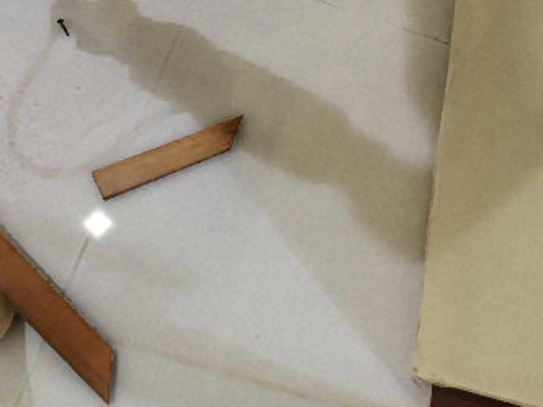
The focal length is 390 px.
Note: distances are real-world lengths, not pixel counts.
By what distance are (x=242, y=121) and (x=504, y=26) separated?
1.064ft

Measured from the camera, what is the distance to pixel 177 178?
438 millimetres

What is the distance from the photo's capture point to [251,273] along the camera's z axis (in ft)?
1.40

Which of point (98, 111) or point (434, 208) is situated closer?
point (98, 111)

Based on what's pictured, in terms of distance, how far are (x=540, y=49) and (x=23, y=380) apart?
578mm

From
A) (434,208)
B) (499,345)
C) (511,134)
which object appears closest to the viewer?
(499,345)

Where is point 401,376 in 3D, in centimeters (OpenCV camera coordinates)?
(13.5, 17.8, 42.8)

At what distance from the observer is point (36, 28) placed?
455mm

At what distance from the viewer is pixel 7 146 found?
1.349 feet

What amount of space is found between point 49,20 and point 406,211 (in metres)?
0.50

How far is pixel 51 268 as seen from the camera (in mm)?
388

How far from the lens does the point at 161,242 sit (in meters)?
0.42

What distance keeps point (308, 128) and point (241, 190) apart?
12.0 cm

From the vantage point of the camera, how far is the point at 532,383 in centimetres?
29.0

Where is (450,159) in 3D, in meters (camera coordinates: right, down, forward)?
(0.214, -0.057, 0.477)

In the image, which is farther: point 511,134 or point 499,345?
point 511,134

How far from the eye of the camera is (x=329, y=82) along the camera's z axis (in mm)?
514
